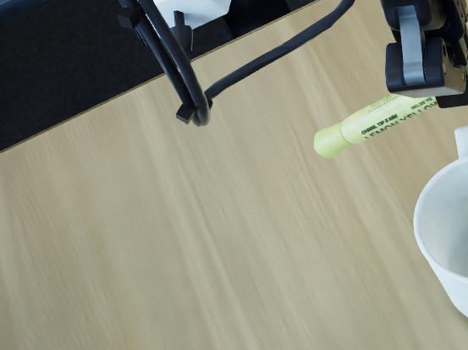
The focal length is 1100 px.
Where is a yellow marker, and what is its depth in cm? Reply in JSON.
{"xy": [394, 105], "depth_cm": 62.8}
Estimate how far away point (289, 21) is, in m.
0.928
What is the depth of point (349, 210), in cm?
81.7
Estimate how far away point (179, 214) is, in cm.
84.8
